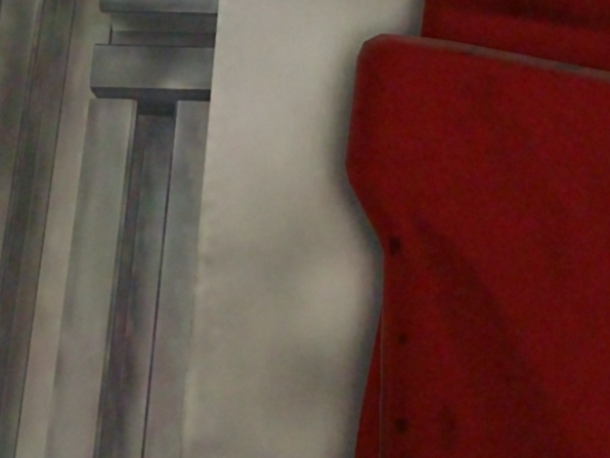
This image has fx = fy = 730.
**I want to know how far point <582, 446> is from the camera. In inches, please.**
About 4.4 inches

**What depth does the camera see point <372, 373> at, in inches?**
About 4.7 inches

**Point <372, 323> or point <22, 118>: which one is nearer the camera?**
Point <372, 323>

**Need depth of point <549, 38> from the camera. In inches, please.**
About 5.3 inches

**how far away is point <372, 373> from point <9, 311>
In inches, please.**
About 4.2 inches

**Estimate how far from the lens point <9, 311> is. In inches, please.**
About 7.3 inches

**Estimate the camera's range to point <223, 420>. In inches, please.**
About 4.9 inches

